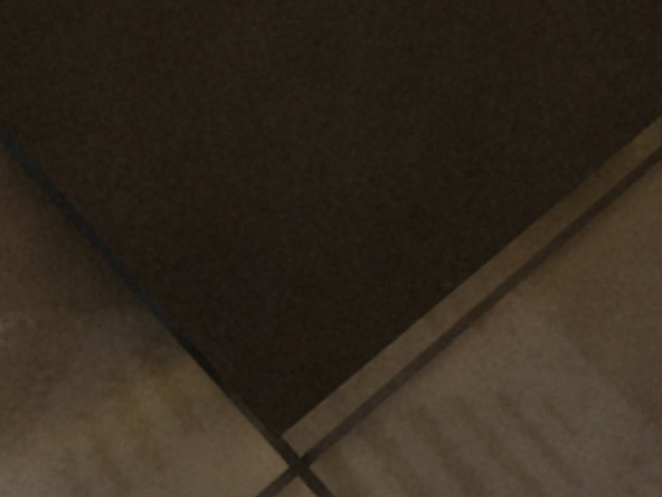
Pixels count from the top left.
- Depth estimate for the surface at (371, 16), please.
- 6.2 inches
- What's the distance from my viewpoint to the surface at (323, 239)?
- 6.4 inches
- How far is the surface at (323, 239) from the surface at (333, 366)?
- 0.8 inches
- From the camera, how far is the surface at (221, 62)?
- 6.0 inches
